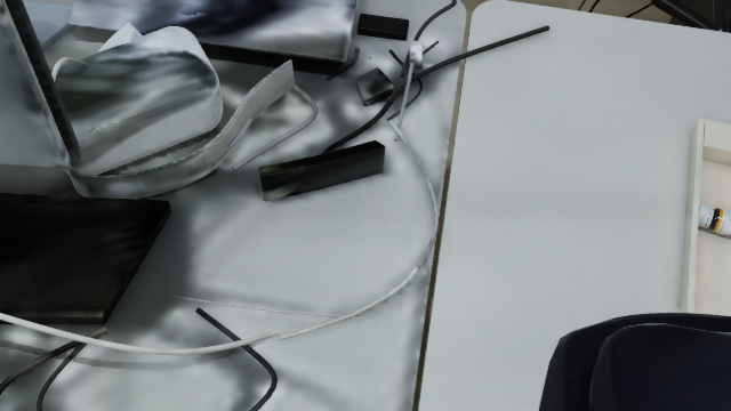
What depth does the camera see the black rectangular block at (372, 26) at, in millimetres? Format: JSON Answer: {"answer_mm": 1023}
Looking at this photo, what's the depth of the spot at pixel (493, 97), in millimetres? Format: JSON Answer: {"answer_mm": 993}
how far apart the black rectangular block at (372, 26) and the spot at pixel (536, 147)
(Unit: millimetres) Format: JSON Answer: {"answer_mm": 232}
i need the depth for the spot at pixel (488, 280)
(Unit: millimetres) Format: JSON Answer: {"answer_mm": 871}
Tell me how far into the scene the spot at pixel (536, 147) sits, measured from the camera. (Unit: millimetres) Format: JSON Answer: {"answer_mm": 958}
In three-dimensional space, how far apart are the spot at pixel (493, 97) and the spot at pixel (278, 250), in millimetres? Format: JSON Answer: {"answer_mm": 301}
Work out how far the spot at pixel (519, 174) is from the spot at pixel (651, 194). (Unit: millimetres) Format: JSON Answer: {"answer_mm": 137}
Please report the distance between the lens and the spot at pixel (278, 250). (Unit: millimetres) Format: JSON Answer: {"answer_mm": 879}
